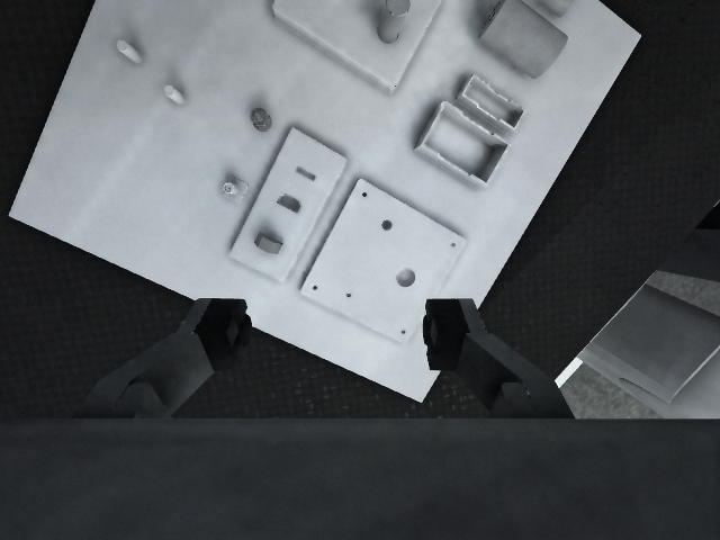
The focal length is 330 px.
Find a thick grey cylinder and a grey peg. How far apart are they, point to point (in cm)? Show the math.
Thick grey cylinder: pixel (534, 44), depth ≈ 24.8 cm
Grey peg: pixel (388, 18), depth ≈ 22.3 cm
Offset in the image plane ≈ 11.2 cm
Depth offset = 24.8 - 22.3 = 2.5 cm
Straight-line distance = √(offset in the image plane² + depth offset²) = √(11.2² + 2.5²) = 11.5 cm
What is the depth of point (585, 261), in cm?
32.7
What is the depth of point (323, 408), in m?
0.32
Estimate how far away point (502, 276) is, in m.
0.32
